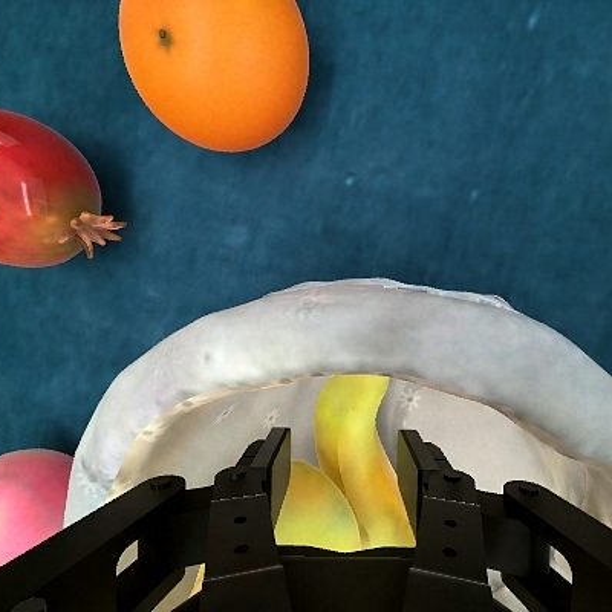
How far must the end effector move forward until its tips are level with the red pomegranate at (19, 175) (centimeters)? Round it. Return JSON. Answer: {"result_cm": 3}
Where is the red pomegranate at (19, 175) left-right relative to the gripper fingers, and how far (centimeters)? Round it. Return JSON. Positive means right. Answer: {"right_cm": -15}
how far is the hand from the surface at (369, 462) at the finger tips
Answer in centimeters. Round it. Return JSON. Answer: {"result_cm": 5}
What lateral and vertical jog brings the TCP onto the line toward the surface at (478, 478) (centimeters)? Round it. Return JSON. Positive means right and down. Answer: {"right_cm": 7, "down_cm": 4}
